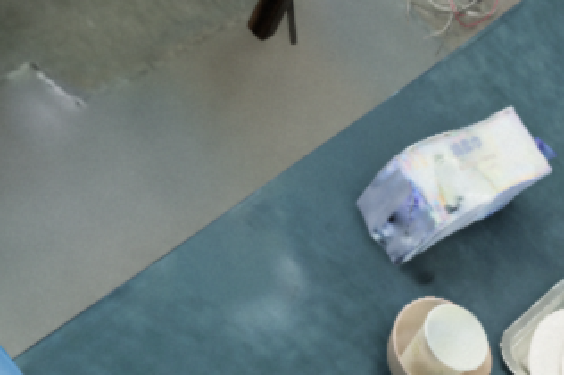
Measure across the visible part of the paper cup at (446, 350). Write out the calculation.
Actual size ≈ 6.4 cm
Edges: (423, 327), (467, 371)
Size in the image = √((467 − 423)² + (371 − 327)²) = 62 px
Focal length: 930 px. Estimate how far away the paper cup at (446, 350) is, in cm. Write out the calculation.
Distance from the camera = focal length × actual size / size in the image = 930 × 6.4 / 62 = 96.0 cm
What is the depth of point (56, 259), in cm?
174.3
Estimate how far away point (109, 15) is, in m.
2.058
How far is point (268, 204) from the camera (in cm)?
106.0
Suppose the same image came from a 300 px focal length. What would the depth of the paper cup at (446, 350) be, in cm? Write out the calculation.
Distance from the camera = focal length × actual size / size in the image = 300 × 6.4 / 62 = 31.0 cm
